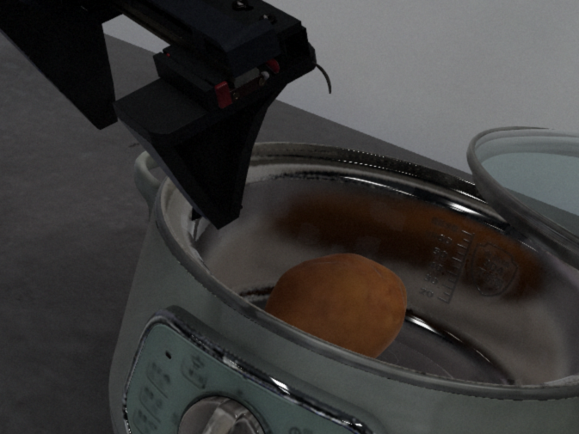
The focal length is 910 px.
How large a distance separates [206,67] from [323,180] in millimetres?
257

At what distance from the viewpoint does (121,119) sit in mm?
277

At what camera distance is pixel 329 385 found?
0.329 m

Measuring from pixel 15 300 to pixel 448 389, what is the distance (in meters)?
0.325

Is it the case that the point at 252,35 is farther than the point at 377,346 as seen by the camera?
No

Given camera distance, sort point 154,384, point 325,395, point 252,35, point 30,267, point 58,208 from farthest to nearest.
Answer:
point 58,208
point 30,267
point 154,384
point 325,395
point 252,35

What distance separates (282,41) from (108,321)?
1.074ft

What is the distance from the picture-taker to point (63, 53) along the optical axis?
0.371 meters

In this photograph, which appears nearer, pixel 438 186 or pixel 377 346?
pixel 377 346

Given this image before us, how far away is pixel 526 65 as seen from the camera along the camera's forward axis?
0.927m

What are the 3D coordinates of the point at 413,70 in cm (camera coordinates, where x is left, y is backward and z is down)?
(-13.5, -98.5, -16.1)

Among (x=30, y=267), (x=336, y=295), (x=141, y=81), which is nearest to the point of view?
(x=336, y=295)

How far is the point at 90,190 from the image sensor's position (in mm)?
724

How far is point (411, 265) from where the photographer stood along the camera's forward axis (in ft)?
1.774

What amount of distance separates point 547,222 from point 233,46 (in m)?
0.138

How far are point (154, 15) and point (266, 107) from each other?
0.046 meters

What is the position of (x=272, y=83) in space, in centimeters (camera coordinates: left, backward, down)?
(0.5, -27.4, -4.0)

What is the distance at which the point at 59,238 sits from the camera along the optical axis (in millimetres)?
641

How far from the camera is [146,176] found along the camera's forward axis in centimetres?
46.5

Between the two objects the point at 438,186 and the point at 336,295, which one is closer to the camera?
the point at 336,295

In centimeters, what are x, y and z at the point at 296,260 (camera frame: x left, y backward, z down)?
(-0.4, -53.5, 2.6)

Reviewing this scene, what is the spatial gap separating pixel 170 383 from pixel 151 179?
13.7cm

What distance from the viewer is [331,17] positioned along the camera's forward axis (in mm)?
1012
